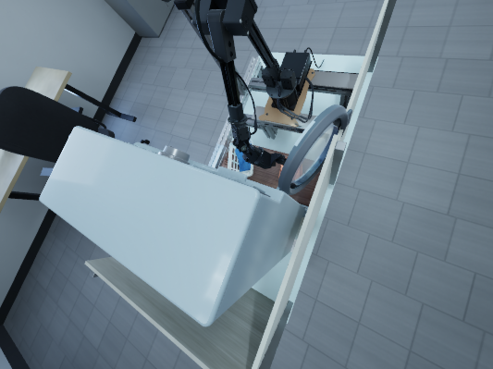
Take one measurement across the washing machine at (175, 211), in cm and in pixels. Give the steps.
True size ≈ 40.2 cm
Opposite edges: (69, 137), (265, 274)
Apparent size = √((265 - 69)² + (274 - 137)²) = 239 px
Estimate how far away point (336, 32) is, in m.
1.725
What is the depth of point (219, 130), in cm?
191.4
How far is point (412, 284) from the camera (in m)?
1.165
